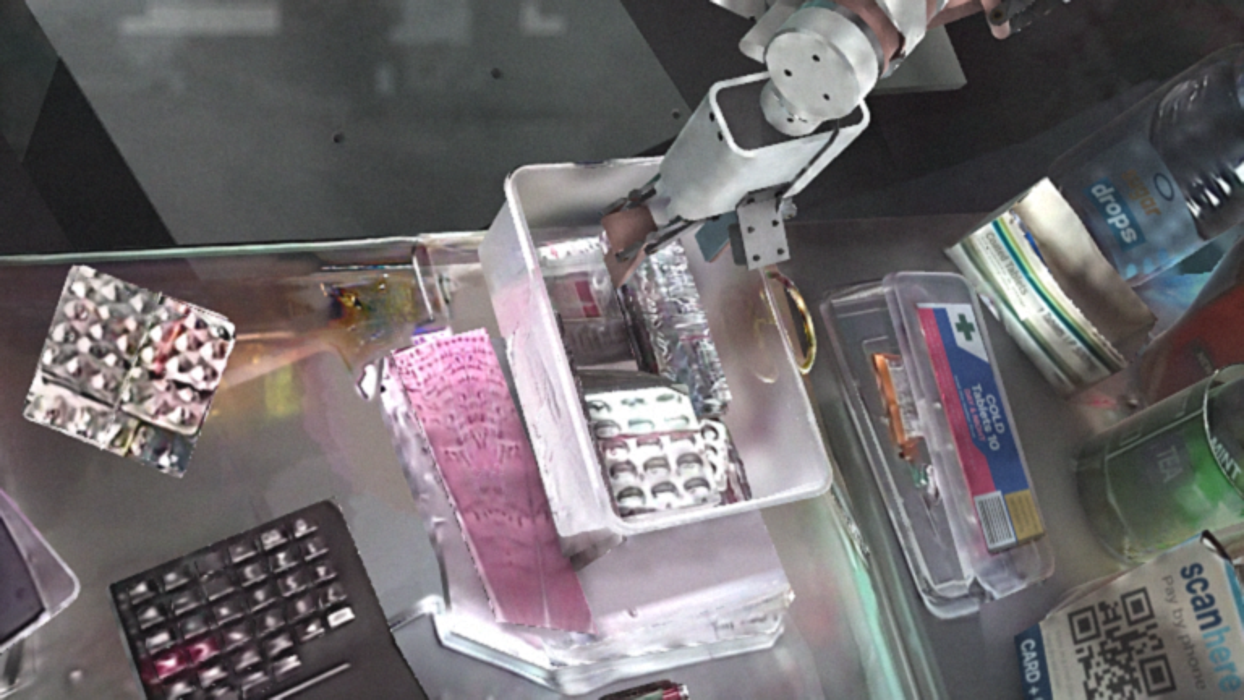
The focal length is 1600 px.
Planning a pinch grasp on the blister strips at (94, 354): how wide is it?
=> Around 93 mm
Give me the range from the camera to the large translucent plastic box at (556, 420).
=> Around 933 mm
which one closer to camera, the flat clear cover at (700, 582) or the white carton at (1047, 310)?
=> The flat clear cover
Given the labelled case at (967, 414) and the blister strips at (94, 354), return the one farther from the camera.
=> The labelled case
